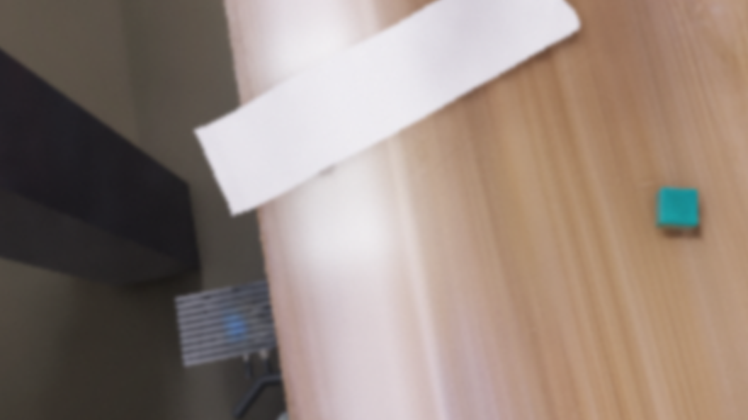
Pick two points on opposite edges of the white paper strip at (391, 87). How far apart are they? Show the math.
True size ≈ 7.6 cm
Edges: (366, 41), (411, 123)
Size in the image = √((411 - 366)² + (123 - 41)²) = 94 px
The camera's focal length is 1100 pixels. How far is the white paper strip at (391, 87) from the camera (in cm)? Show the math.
Depth = focal length × true size / size in the image = 1100 × 7.6 / 94 = 88.9 cm
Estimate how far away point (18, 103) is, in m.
1.04
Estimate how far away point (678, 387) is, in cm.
79.0
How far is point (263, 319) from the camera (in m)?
1.34
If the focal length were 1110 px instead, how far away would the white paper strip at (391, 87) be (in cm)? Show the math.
Depth = focal length × true size / size in the image = 1110 × 7.6 / 94 = 89.7 cm
